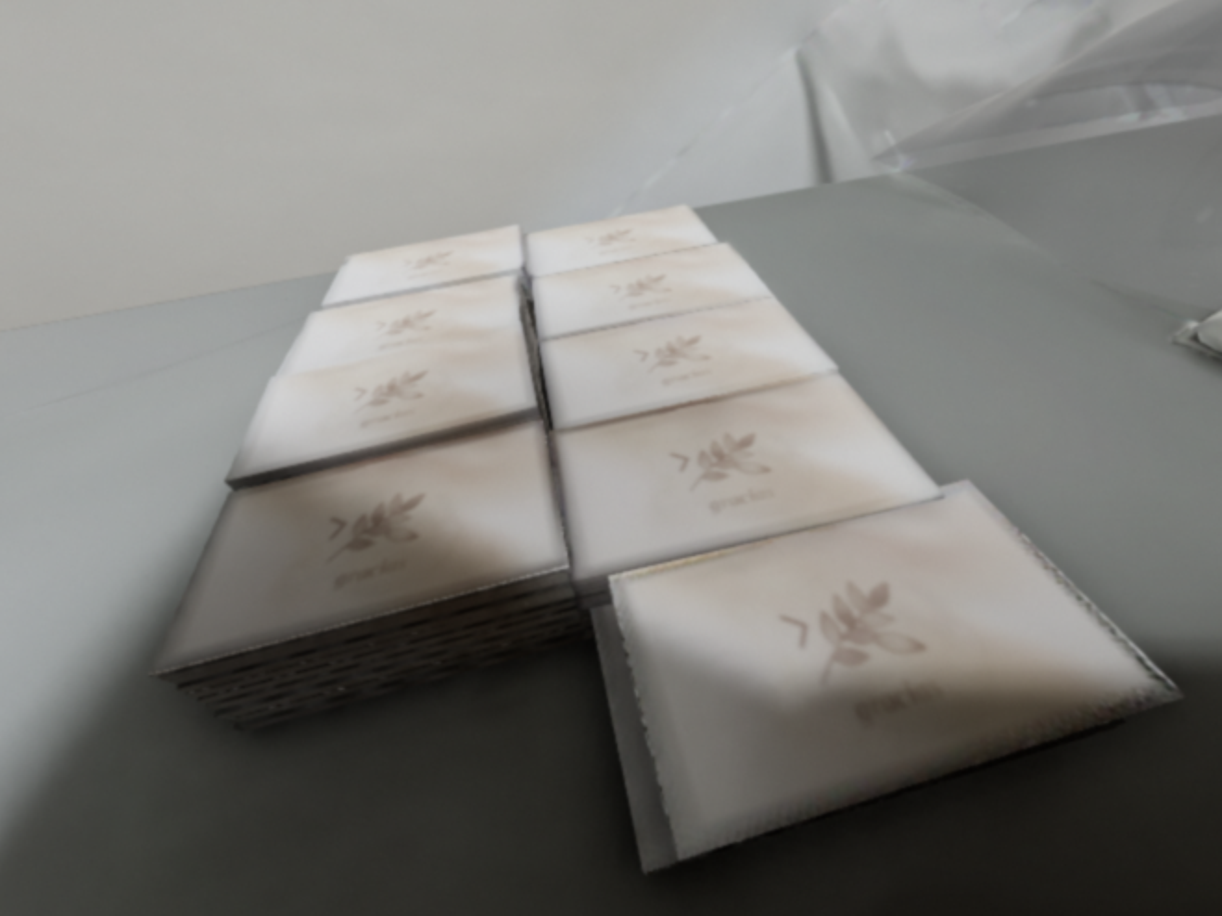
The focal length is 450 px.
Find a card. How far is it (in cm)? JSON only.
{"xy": [475, 529], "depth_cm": 11.0}
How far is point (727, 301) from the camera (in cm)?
17.2
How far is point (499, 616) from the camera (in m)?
0.109
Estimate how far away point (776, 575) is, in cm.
9.9
